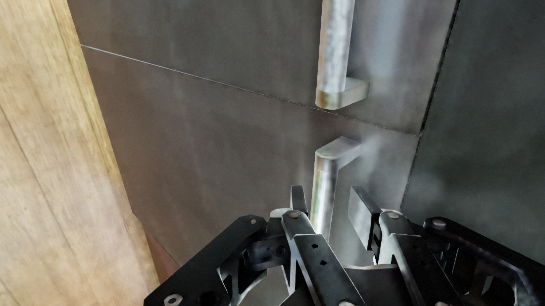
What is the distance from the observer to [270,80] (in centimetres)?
20.2

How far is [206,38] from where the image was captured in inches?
9.48

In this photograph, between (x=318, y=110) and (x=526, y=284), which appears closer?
(x=526, y=284)

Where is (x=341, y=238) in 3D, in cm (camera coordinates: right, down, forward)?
(5.2, 6.5, 20.0)

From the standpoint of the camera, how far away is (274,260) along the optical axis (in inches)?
4.66

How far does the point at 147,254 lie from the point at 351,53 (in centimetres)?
96.4

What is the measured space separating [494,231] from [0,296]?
0.957 m

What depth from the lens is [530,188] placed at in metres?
0.110

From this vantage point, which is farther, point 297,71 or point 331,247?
point 331,247

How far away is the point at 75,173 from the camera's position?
2.228 feet

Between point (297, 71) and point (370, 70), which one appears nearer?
point (370, 70)

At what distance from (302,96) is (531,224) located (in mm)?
137

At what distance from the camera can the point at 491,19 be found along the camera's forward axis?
0.104 meters

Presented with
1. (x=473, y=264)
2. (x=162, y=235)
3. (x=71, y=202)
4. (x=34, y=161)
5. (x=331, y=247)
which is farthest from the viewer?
(x=71, y=202)

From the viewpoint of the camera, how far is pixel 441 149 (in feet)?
0.430

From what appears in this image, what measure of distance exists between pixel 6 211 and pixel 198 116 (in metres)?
0.614

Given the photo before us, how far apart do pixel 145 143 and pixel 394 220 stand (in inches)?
16.69

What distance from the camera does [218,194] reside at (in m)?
0.322

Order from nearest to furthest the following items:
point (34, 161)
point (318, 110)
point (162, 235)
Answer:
point (318, 110), point (162, 235), point (34, 161)

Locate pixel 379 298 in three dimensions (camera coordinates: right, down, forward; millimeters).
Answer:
(32, 43, 78)

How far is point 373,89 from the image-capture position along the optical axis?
147mm

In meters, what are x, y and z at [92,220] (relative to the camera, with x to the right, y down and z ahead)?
(-0.484, 0.184, 0.742)

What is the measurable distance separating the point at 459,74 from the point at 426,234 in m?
0.072
